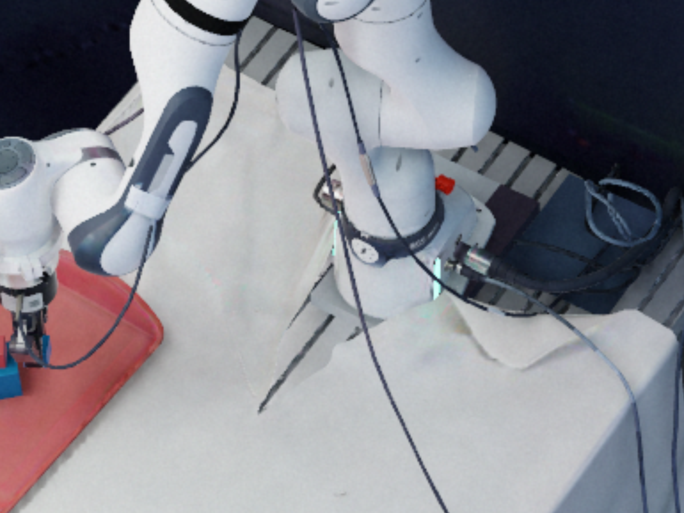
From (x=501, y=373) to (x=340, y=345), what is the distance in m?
0.20

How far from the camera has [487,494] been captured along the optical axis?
4.34 metres

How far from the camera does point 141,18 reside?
13.108 feet

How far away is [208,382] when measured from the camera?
4458mm

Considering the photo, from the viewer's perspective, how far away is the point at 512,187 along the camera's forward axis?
463.1cm

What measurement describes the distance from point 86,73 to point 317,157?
0.63 metres

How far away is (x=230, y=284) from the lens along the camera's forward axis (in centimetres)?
454.5

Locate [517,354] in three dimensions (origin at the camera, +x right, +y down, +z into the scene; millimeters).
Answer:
(214, 119, 4451)

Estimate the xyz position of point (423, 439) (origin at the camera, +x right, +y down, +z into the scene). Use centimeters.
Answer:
(9.8, 21.9, 439.5)

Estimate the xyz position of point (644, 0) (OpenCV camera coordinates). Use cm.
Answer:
(36.2, -30.6, 438.5)

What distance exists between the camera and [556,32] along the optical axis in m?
4.53

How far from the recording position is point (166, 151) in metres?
4.01

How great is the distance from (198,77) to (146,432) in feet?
1.95

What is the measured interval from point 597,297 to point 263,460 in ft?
1.54

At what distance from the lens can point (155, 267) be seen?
456.3 cm

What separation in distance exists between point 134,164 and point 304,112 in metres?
0.29

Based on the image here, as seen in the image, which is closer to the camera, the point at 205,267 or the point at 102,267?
the point at 102,267

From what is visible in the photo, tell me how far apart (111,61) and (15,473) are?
0.93 m

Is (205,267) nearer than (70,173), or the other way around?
(70,173)

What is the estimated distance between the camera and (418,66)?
4155 mm
